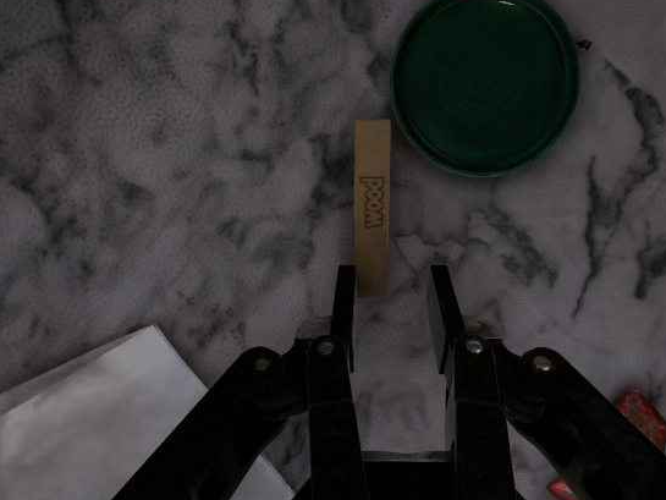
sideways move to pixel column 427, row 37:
1.7 centimeters to the right
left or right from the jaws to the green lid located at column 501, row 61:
Right
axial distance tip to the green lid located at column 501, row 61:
6.9 centimeters
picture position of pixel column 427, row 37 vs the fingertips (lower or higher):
Higher
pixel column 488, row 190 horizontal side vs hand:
Right
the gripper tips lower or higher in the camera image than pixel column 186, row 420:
Higher
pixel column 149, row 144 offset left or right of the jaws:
11.5 centimeters to the left
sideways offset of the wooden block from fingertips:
0.8 centimeters to the left
